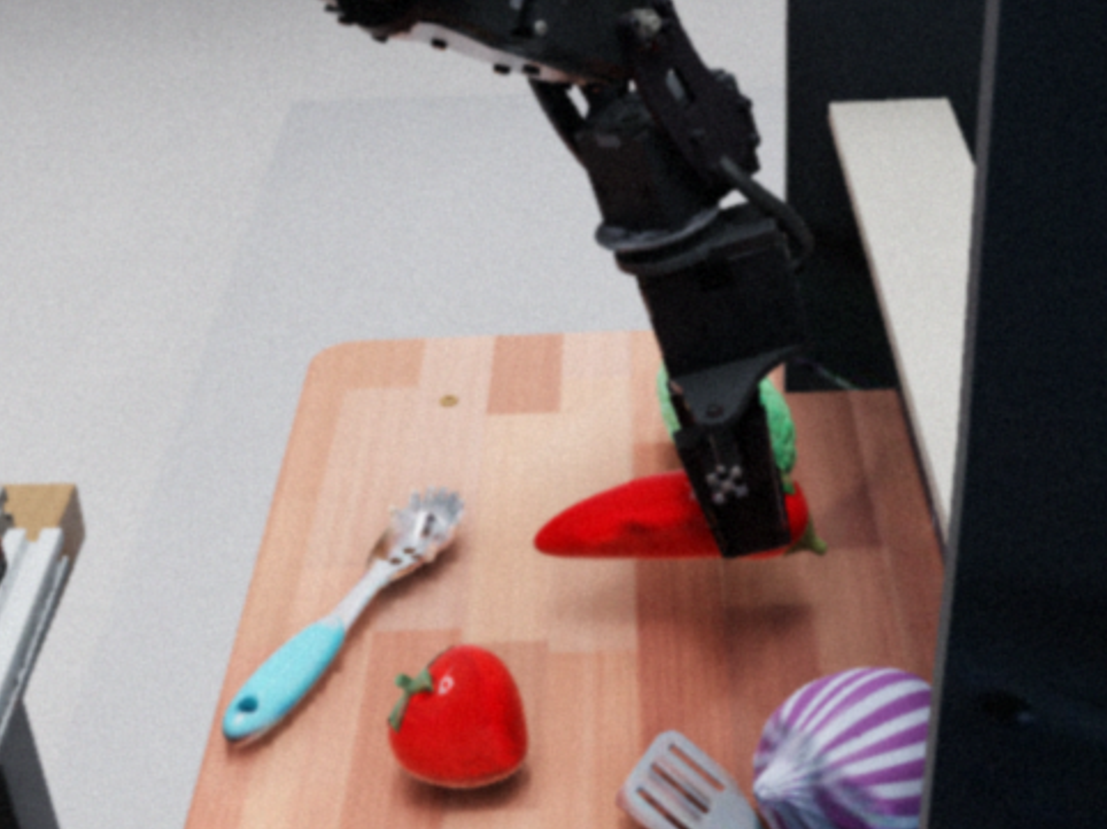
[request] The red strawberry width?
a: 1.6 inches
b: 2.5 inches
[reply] a
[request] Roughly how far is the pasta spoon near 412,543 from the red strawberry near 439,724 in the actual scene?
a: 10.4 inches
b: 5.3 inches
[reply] b
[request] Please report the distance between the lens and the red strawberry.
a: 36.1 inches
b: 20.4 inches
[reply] b
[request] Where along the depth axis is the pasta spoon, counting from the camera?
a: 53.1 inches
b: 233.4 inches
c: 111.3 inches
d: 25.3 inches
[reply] d
